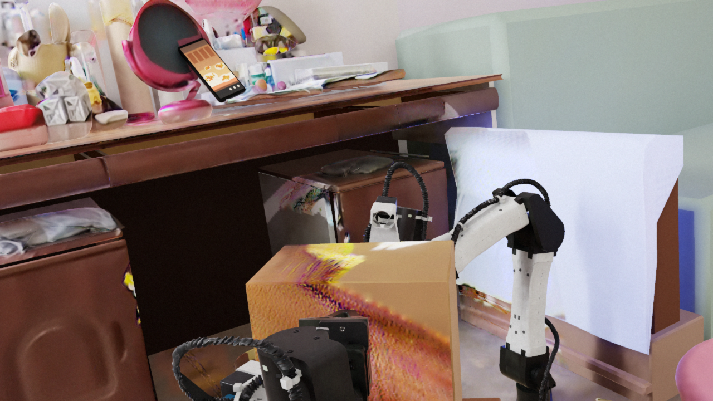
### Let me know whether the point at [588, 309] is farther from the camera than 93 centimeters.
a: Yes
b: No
a

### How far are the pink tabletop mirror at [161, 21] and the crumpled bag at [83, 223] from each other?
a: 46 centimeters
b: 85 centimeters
a

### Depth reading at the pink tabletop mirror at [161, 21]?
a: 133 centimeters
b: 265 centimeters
a

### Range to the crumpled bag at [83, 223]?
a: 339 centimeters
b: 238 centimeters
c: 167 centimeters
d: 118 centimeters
d

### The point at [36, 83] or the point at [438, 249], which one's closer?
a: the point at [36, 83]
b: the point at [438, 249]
b

